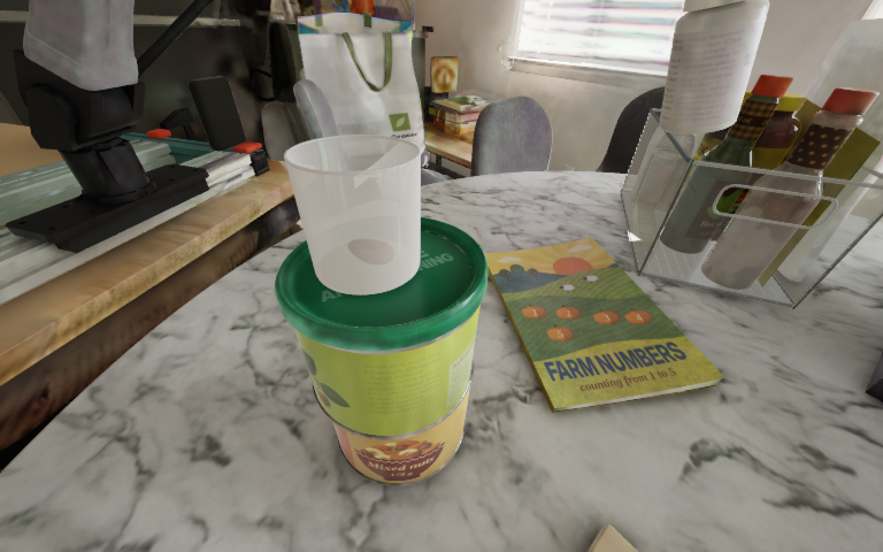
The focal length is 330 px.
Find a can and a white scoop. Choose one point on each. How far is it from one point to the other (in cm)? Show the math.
Can: pixel (351, 395), depth ≈ 13.1 cm
White scoop: pixel (382, 190), depth ≈ 10.4 cm
Difference in the image plane ≈ 7.5 cm
Depth difference = 13.1 - 10.4 = 2.7 cm
Distance = sqrt(difference in the image plane^2 + depth difference^2) = sqrt(7.5^2 + 2.7^2) = 8.0 cm
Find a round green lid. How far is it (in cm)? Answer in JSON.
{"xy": [373, 323], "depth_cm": 11.5}
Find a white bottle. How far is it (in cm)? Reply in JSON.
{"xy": [703, 87], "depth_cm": 25.0}
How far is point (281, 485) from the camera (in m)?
0.188
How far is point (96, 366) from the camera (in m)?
0.365
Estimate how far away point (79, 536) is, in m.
0.167
